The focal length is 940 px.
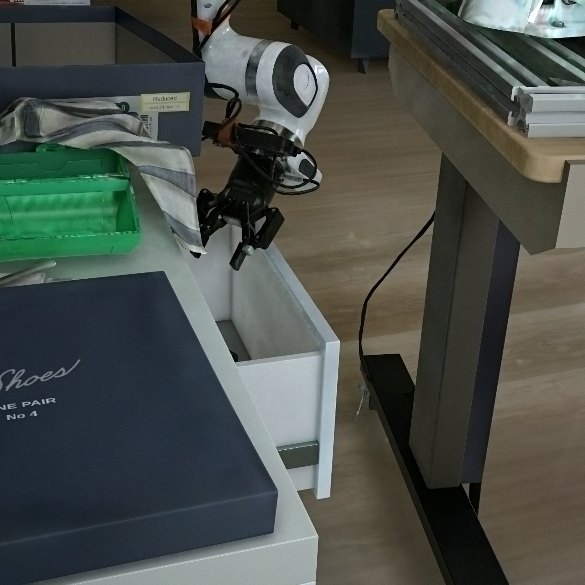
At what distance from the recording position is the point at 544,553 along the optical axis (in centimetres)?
140.8

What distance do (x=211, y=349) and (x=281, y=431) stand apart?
0.540 m

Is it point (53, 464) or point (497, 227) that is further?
point (497, 227)

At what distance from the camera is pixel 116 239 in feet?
2.738

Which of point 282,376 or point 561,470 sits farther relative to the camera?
point 561,470

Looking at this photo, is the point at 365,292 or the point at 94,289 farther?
the point at 365,292

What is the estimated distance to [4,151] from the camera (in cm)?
97.9

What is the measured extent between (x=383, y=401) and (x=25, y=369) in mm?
969

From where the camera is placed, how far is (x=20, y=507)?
1.675 feet

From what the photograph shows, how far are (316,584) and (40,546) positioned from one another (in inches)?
35.53

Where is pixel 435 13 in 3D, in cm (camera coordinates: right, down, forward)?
(18.2, -35.5, 120.0)

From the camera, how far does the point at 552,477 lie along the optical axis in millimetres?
1566

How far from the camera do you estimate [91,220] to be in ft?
2.912

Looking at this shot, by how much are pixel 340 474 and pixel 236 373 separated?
89.2cm

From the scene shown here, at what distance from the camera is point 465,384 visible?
1259mm

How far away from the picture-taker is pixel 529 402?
1758mm

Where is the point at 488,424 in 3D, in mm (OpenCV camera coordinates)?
(278, 187, 1337)

